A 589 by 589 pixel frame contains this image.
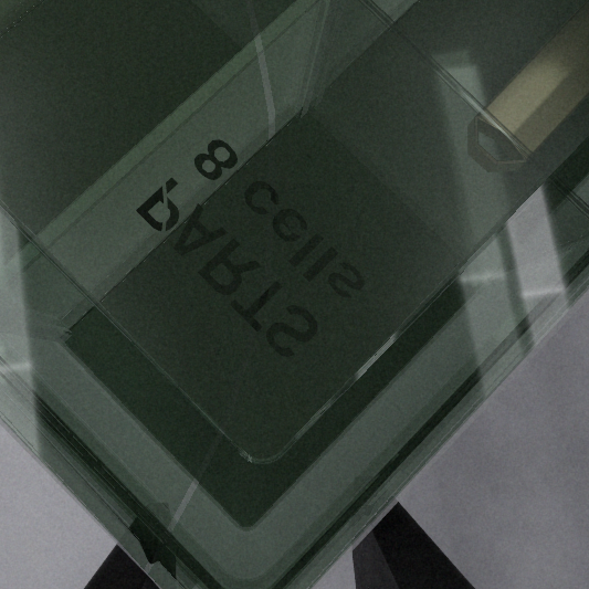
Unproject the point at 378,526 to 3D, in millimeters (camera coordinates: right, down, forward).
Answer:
(10, 27, 91)

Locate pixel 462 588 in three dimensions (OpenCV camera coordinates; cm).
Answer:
(1.6, 2.8, 7.7)

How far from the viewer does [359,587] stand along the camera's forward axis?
0.347 feet

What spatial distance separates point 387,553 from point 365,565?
1.5 cm

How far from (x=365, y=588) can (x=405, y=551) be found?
19 mm

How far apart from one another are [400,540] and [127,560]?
1.22 inches

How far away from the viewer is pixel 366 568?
0.097m

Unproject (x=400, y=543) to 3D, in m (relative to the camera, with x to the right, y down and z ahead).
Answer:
(0.012, 0.027, 0.086)

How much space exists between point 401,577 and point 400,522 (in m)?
0.013

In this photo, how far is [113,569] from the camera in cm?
8.8

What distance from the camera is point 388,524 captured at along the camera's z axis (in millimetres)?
91

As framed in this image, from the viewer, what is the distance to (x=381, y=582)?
0.087m

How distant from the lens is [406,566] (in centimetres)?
8.1

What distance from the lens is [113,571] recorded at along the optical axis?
0.287 ft

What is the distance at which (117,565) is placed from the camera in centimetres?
8.9

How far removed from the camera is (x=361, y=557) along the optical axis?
0.102 metres
